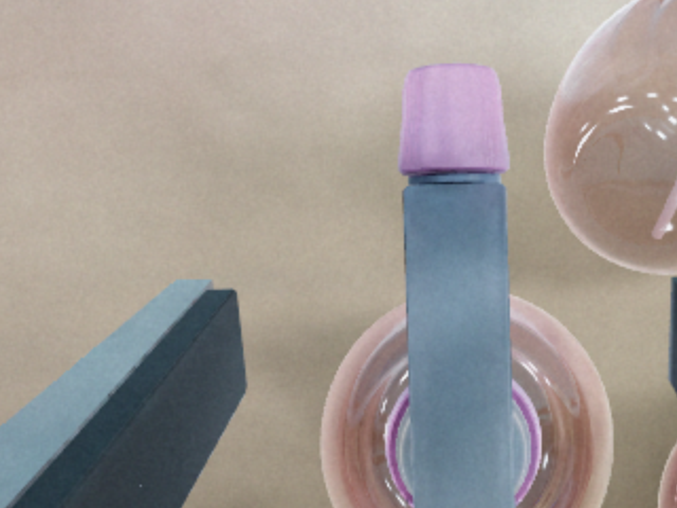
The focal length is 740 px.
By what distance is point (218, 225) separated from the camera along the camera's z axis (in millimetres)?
309

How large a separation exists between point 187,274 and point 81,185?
0.059 meters

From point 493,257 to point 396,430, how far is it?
0.183 feet

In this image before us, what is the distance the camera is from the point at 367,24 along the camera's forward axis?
315 mm

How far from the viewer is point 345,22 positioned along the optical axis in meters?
0.317

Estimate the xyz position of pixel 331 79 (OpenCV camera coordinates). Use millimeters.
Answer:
(-2, -74, 313)

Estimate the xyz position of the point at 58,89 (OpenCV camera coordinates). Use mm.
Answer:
(-115, -70, 334)

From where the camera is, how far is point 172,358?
2.69 inches

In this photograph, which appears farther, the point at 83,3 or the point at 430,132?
the point at 83,3

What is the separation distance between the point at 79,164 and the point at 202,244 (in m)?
0.063

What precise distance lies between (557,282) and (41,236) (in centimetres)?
20.5

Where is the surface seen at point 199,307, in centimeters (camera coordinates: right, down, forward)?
(-1.3, 0.5, 7.9)

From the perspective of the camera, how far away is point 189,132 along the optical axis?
12.57 inches

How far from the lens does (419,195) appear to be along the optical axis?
0.319ft

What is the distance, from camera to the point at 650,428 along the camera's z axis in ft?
0.866

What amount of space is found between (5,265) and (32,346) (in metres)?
0.035

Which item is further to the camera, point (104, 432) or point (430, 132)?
point (430, 132)

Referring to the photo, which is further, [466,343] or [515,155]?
[515,155]

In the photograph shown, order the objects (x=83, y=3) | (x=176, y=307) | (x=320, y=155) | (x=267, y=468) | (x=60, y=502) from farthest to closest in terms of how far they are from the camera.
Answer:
(x=83, y=3) → (x=320, y=155) → (x=267, y=468) → (x=176, y=307) → (x=60, y=502)

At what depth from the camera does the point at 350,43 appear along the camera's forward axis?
31.5 cm

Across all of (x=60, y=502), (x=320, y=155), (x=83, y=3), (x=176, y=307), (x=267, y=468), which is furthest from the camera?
(x=83, y=3)

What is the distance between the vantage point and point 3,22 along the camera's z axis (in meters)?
0.345
